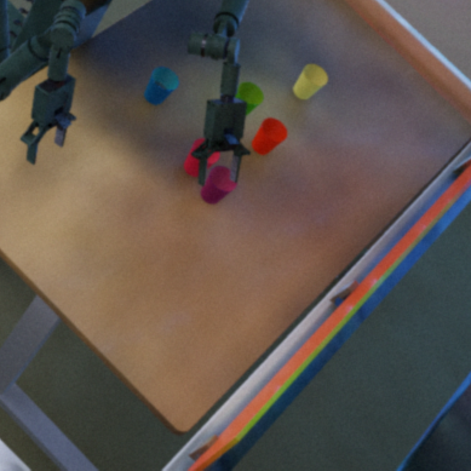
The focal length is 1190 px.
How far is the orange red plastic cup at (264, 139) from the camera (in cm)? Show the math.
Actual span ≈ 10.5 cm
Endpoints: (254, 150), (282, 122)
Span in the image = √((282 - 254)² + (150 - 122)²) = 40 px
Depth = focal length × actual span / span in the image = 1190 × 10.5 / 40 = 312.4 cm
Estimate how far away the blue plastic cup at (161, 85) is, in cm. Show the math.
Actual span ≈ 10.3 cm
Endpoints: (152, 104), (170, 69)
Span in the image = √((170 - 152)² + (104 - 69)²) = 39 px
Depth = focal length × actual span / span in the image = 1190 × 10.3 / 39 = 314.3 cm
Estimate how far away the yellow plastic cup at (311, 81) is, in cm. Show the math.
Actual span ≈ 10.4 cm
Endpoints: (301, 99), (320, 66)
Span in the image = √((320 - 301)² + (99 - 66)²) = 38 px
Depth = focal length × actual span / span in the image = 1190 × 10.4 / 38 = 325.7 cm
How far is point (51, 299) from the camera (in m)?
2.774
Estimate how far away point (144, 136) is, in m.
3.127
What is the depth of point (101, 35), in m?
3.253
